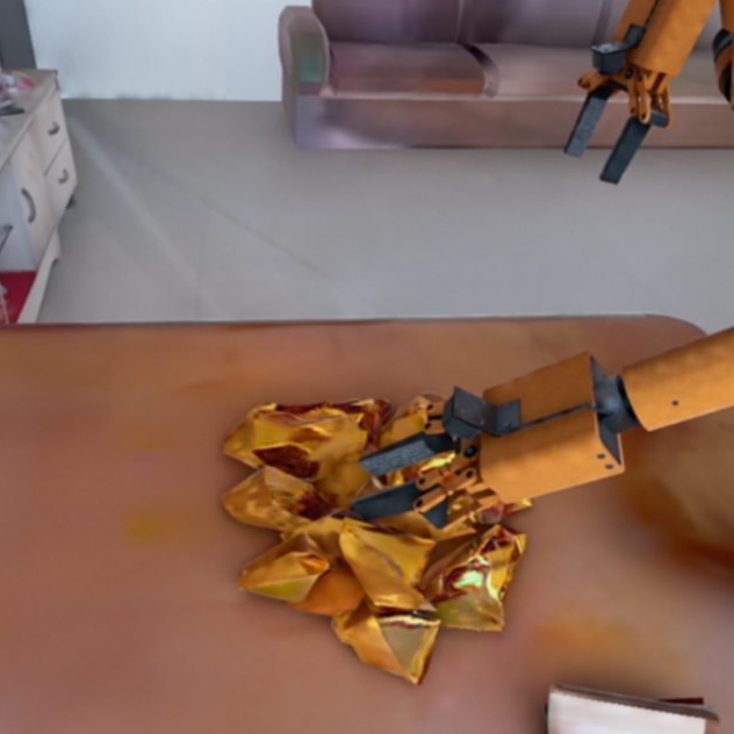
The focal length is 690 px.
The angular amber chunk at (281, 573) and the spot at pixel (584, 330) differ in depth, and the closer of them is the angular amber chunk at (281, 573).
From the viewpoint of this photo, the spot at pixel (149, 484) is 61.7 centimeters away.
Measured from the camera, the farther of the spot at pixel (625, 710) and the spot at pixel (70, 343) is the spot at pixel (70, 343).
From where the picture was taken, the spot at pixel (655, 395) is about 41.8 centimeters away.
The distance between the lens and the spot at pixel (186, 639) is 50.1 centimeters.
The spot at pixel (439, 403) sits 54.2 centimeters from the camera.
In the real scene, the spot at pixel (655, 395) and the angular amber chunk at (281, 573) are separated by 28.3 centimeters, point to point.
